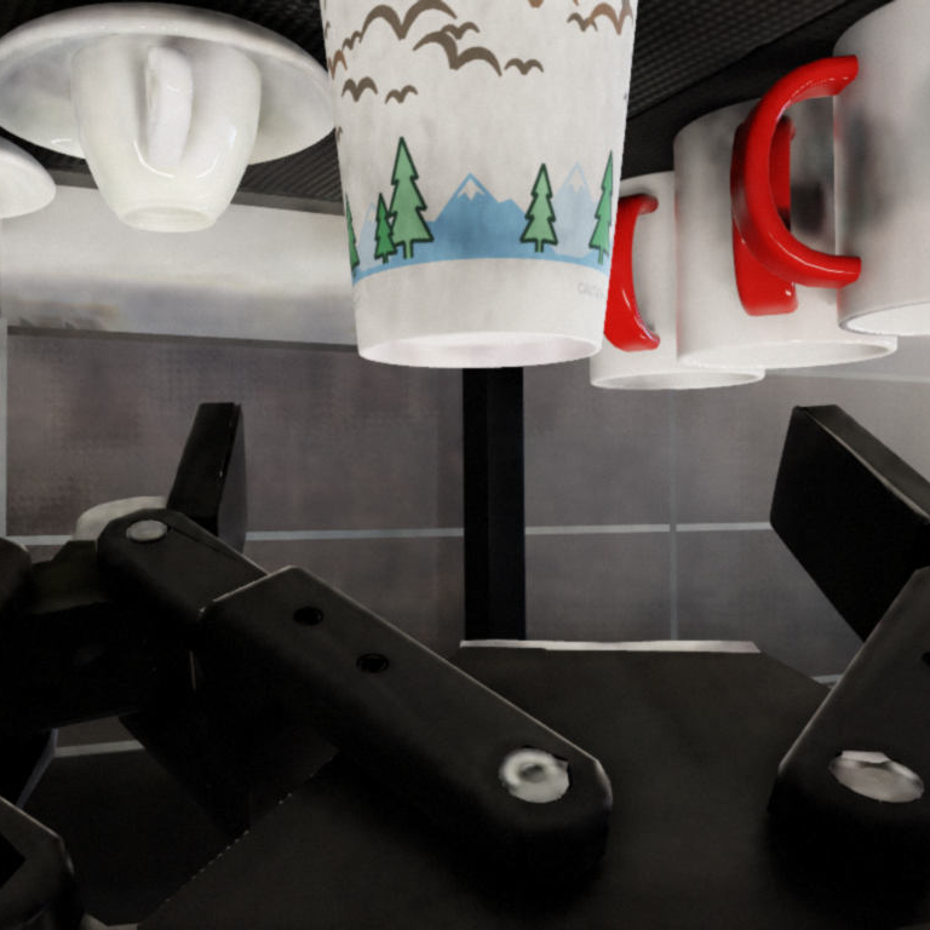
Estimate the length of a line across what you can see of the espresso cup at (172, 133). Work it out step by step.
Real size ~ 5.8 cm
Endpoints: (77, 133), (256, 133)
Apparent size = 256 - 77 = 179 px
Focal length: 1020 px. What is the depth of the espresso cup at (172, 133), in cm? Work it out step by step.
Depth = focal length * real size / apparent size = 1020 * 5.8 / 179 = 33.1 cm
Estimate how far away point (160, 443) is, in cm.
51.5
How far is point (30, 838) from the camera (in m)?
0.08
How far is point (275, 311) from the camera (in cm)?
54.0
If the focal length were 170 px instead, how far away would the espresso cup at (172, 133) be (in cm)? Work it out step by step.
Depth = focal length * real size / apparent size = 170 * 5.8 / 179 = 5.5 cm
